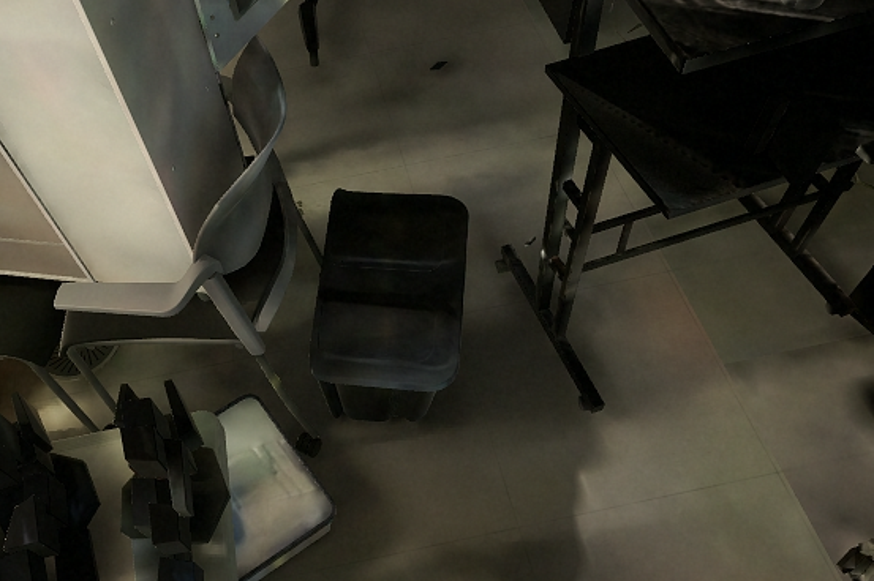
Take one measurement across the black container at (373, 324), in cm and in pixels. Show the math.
True size ≈ 33.2 cm
Opposite edges: (319, 285), (464, 295)
Size in the image = √((464 - 319)² + (295 - 285)²) = 145 px
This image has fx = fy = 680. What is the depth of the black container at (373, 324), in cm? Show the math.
Distance = focal length × true size / size in the image = 680 × 33.2 / 145 = 155.7 cm
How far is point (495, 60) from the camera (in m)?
2.385
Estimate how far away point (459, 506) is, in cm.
156.9
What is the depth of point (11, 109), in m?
0.990
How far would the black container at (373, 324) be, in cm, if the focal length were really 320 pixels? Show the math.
Distance = focal length × true size / size in the image = 320 × 33.2 / 145 = 73.3 cm
